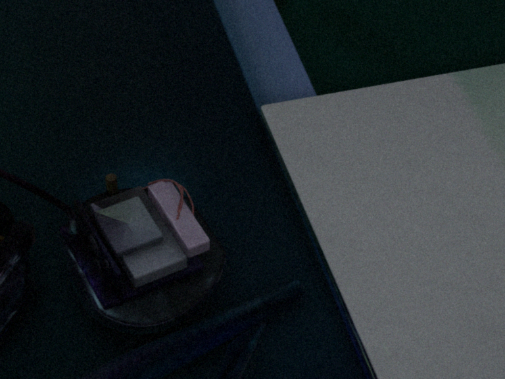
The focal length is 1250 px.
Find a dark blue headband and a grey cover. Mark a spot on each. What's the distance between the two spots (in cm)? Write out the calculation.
Dark blue headband: at (229, 320), depth ≈ 68.6 cm
Grey cover: at (117, 277), depth ≈ 64.9 cm
Offset in the image plane ≈ 6.1 cm
Depth offset = 68.6 − 64.9 = 3.7 cm
Total distance = √(offset in the image plane² + depth offset²) = √(6.1² + 3.7²) = 7.1 cm
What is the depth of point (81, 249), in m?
0.683
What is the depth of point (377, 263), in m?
0.740
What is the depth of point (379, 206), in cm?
77.0
